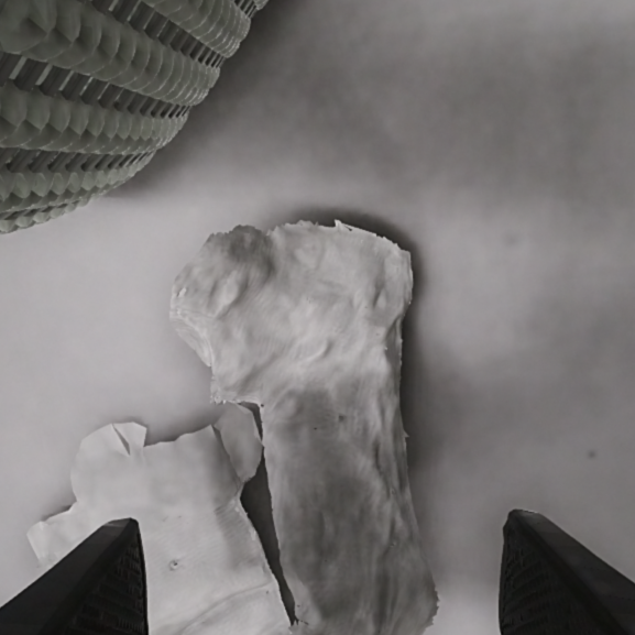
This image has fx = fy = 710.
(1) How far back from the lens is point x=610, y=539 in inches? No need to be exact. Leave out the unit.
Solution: 6
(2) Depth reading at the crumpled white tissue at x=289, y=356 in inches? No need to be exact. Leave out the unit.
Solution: 5
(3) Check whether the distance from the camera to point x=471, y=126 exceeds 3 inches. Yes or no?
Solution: yes
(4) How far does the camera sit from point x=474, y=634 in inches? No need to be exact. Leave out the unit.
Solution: 6
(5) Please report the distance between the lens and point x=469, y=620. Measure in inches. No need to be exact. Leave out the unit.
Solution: 6
